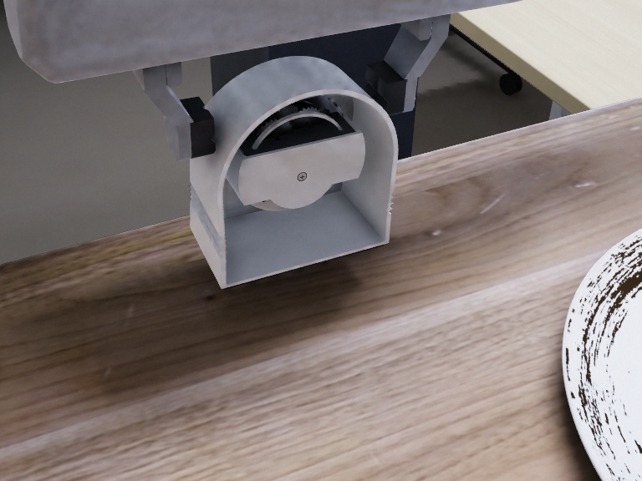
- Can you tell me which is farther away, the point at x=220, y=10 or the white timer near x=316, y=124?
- The white timer near x=316, y=124.
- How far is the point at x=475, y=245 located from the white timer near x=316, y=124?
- ~111 mm.
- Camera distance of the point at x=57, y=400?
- ~356 mm.
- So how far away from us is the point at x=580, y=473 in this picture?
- ~333 mm.
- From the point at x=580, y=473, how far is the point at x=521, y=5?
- ~1004 mm.
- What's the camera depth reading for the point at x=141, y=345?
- ~380 mm.
